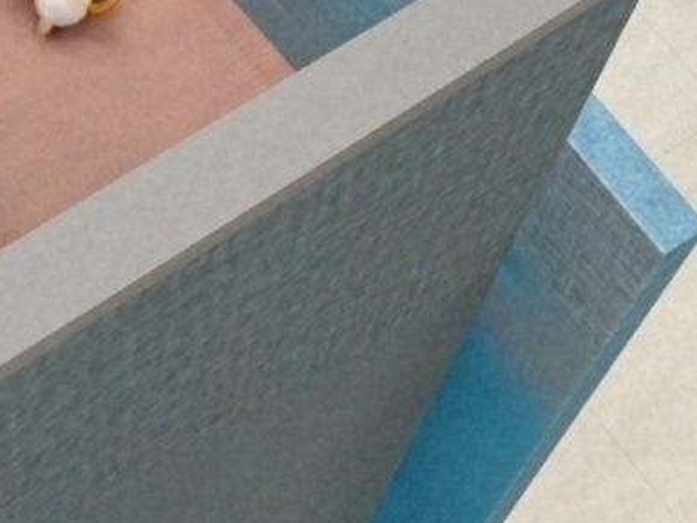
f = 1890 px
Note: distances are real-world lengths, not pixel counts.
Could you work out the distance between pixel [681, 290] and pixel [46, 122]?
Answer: Around 103 cm.
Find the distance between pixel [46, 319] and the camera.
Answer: Around 61 cm.
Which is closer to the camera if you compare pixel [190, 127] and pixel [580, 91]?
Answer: Pixel [580, 91].
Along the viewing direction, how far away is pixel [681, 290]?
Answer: Around 189 cm.
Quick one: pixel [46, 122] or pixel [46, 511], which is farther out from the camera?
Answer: Pixel [46, 122].
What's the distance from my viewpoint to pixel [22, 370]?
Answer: Around 62 cm.
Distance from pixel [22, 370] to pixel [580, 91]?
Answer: Around 30 cm.
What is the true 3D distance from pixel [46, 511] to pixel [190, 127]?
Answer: Around 30 cm.
